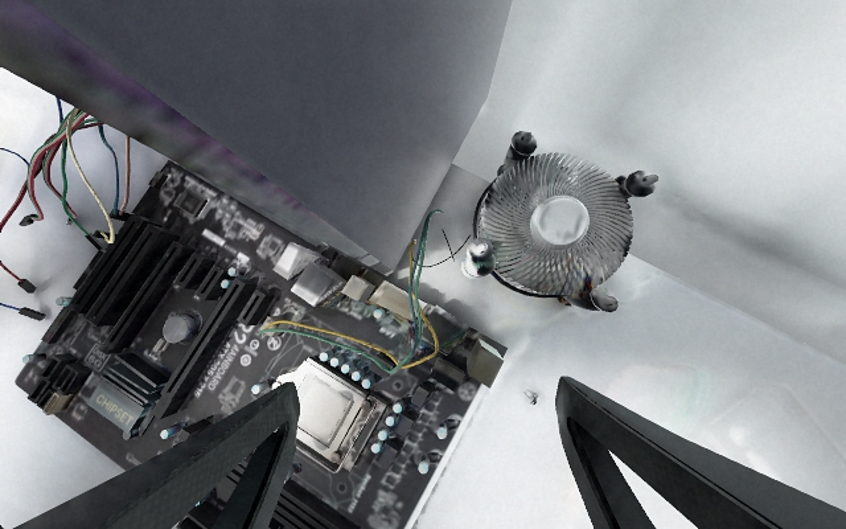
Prompt: am i left of the silver cpu cooler located at [563, 267]
Return a boolean.
Response: true

Prompt: how far do I still have to push forward to be even with the green wire located at [87, 236]
Response: 133 millimeters

Prompt: How far does the hand need to go straight ahead to be even with the silver cpu cooler located at [563, 267]?
Response: 75 millimeters

Prompt: How far ahead of the fingertips is the cream wire located at [70, 122], measured along the gripper's pointing direction?
Response: 98 millimeters

